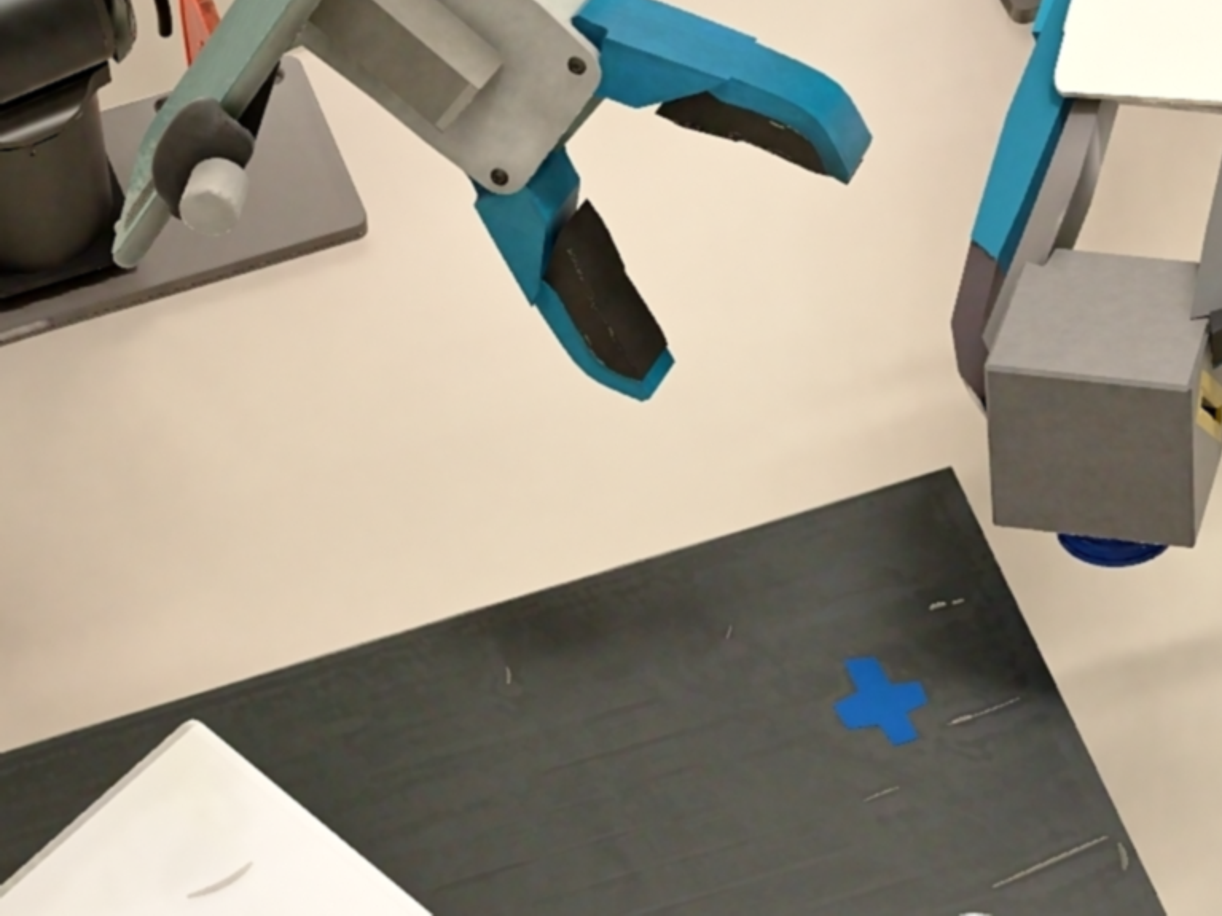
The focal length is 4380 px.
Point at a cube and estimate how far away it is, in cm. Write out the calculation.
Position in the image: (1124, 459)
Opposite edges: (1093, 536), (1121, 255)
Size in the image = √((1121 − 1093)² + (536 − 255)²) = 282 px
Physical size ≈ 9.7 cm
Distance = focal length × physical size / size in the image = 4380 × 9.7 / 282 = 150.7 cm
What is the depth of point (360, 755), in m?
1.519
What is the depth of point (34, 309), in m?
1.815
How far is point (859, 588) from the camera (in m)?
1.564
